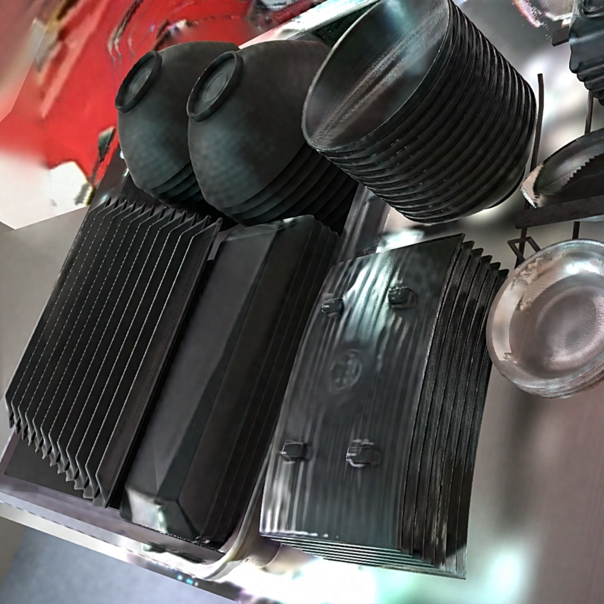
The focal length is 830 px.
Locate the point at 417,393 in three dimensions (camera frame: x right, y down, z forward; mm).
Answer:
(70, 55, 502)

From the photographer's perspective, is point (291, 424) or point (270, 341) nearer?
point (291, 424)

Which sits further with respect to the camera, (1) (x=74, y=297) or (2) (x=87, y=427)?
(1) (x=74, y=297)

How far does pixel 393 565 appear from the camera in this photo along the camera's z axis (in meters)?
0.536

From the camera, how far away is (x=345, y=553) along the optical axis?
0.543 metres

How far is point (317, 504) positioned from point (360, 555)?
45 mm

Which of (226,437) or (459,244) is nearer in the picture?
(459,244)

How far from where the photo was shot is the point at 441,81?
0.525 metres

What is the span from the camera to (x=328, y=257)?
69.6 cm

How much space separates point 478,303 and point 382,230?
18.8 cm

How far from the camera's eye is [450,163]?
0.557 m

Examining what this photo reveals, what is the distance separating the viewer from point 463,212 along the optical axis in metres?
0.591

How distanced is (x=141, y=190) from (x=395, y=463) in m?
0.734

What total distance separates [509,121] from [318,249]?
199 mm

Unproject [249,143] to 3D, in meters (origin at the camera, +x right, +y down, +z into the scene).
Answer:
(-0.044, -0.134, 0.705)

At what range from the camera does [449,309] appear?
1.749ft

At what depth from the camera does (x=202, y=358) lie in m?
0.685
